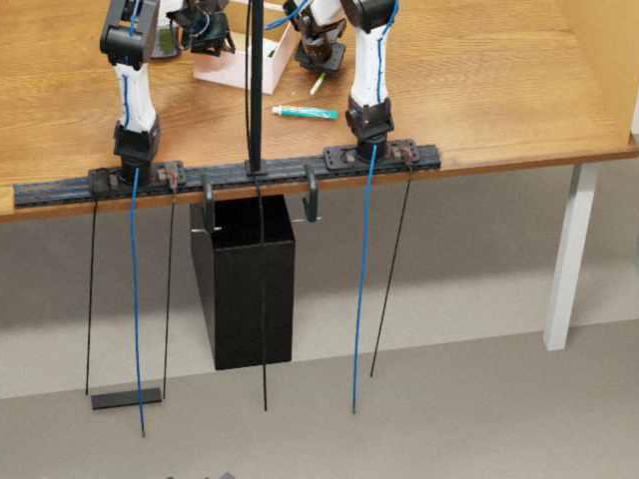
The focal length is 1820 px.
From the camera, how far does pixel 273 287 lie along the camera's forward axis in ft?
14.009

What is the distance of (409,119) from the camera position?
13.138ft

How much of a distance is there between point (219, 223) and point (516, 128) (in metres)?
0.728

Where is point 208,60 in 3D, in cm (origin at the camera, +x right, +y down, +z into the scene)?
(-24.6, -39.6, 402.8)

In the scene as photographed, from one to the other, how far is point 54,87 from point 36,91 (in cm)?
4.1

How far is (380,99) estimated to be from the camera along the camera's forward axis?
3.773m

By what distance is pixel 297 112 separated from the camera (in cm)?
398.0

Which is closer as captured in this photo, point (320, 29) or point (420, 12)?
point (320, 29)

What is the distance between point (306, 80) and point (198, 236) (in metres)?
0.589

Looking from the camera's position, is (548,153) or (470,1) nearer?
(548,153)

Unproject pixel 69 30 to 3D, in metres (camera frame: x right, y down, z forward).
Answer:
(-0.574, -0.480, 4.184)

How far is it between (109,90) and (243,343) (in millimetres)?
734

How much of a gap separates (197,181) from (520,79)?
80.8cm

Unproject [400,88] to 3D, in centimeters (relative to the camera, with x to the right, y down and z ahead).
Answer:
(18.2, -33.8, 407.8)

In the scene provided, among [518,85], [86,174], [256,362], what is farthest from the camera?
[256,362]

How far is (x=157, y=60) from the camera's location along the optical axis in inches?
161.95

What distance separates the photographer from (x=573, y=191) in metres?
4.163

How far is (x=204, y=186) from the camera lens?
12.385 ft

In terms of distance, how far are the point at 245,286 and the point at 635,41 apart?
1072 mm

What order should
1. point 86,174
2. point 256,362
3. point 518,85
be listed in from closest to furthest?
point 86,174, point 518,85, point 256,362

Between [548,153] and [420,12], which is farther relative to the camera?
[420,12]

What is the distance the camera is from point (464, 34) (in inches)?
166.26

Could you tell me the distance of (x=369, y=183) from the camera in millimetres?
3839
